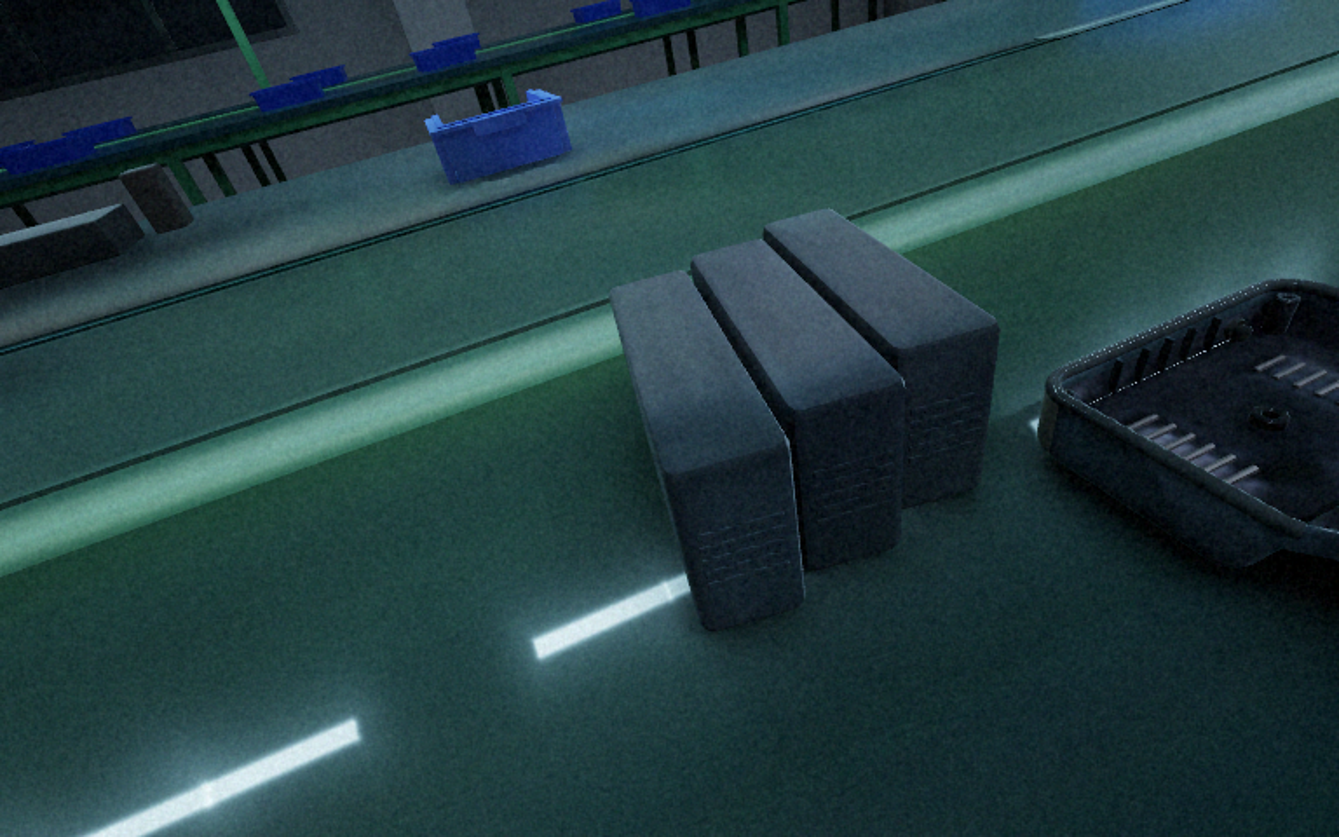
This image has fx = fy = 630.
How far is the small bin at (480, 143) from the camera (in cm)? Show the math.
Real span ≈ 13.4 cm
Edges: (437, 151), (563, 118)
Apparent span = √((563 - 437)² + (151 - 118)²) = 130 px
Distance = focal length × real span / apparent span = 630 × 13.4 / 130 = 64.9 cm
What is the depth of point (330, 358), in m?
0.350
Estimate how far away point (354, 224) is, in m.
0.600
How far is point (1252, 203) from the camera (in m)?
0.290
